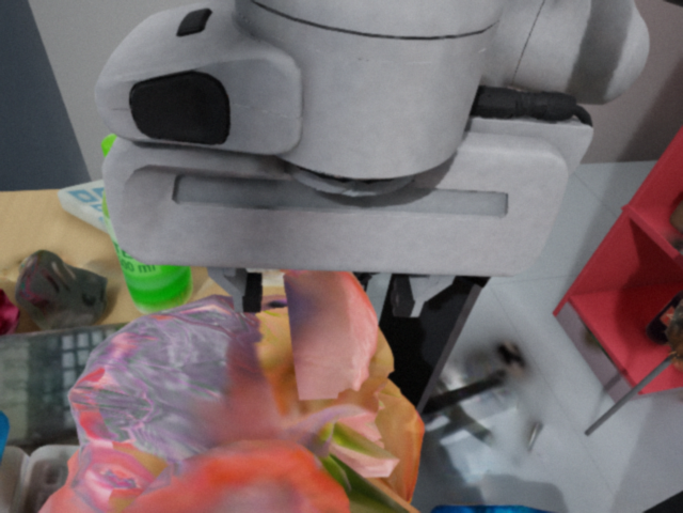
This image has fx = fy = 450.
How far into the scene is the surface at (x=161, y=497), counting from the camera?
The camera is 23.1 cm from the surface at (x=161, y=497).

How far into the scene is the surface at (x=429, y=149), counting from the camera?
The camera is 15.0 cm from the surface at (x=429, y=149).

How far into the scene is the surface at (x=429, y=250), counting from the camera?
The camera is 21.2 cm from the surface at (x=429, y=250).

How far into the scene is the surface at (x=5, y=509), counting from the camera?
The camera is 30.0 cm from the surface at (x=5, y=509).

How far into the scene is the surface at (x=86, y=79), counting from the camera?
The camera is 153.8 cm from the surface at (x=86, y=79).

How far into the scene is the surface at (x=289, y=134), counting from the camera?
The camera is 14.1 cm from the surface at (x=289, y=134).

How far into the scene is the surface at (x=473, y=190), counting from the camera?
Close to 19.2 cm.

